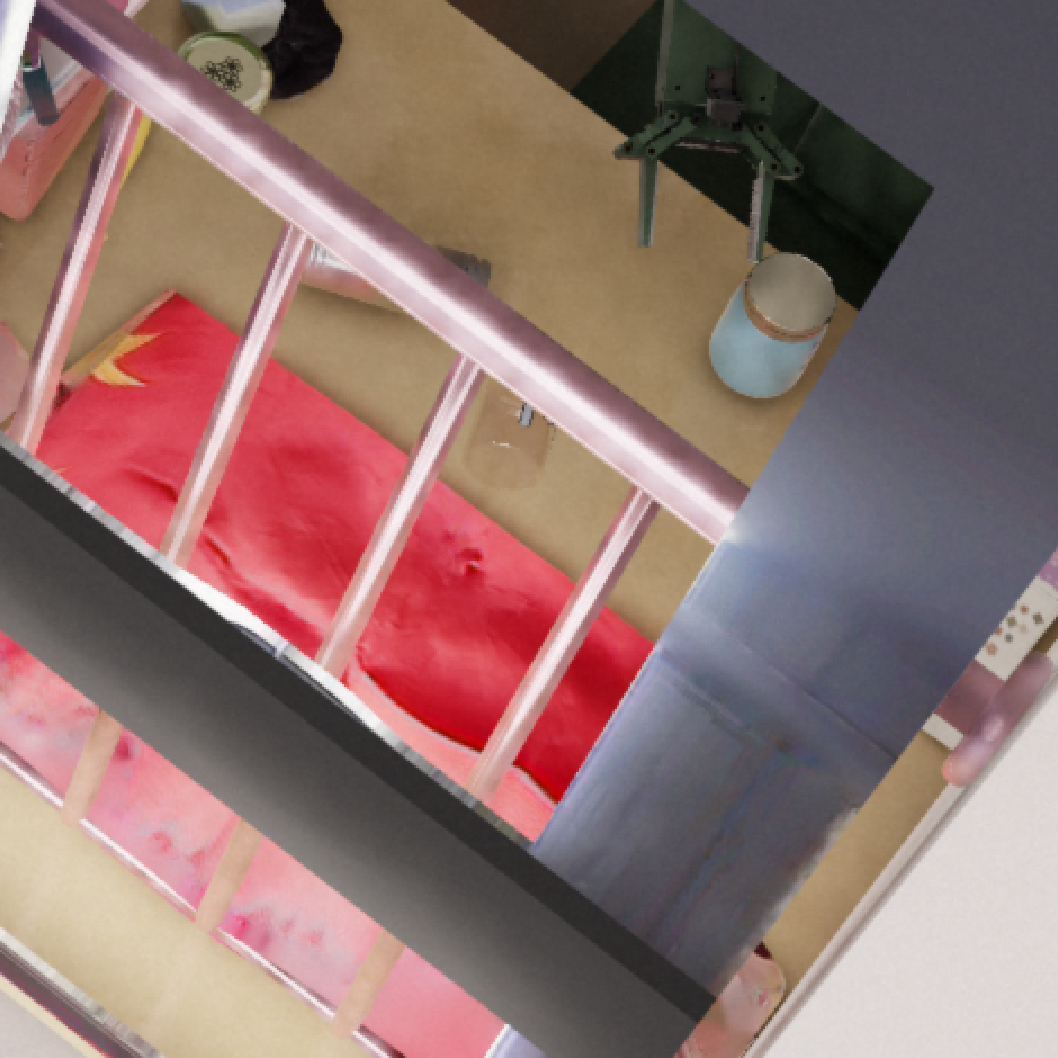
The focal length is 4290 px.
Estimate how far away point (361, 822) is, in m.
2.696
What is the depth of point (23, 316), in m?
3.507
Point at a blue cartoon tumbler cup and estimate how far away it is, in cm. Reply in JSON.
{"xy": [759, 334], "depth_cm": 357.6}
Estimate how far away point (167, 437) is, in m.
3.468
